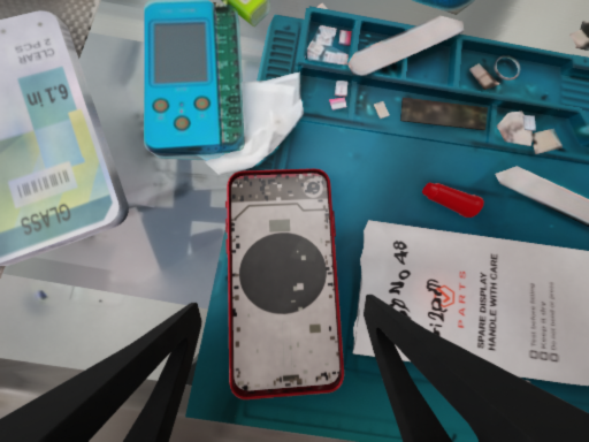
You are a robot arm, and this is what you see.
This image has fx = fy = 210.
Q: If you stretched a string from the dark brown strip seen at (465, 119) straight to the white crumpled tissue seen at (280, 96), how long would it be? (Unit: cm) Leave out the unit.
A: 14.3
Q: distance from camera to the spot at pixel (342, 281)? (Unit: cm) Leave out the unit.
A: 14.7
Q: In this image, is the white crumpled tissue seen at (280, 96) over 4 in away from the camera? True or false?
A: true
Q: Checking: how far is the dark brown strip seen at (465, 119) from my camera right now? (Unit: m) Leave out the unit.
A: 0.163
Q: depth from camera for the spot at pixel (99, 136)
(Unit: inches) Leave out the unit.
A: 5.7
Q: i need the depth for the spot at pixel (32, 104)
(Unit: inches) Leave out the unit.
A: 5.7
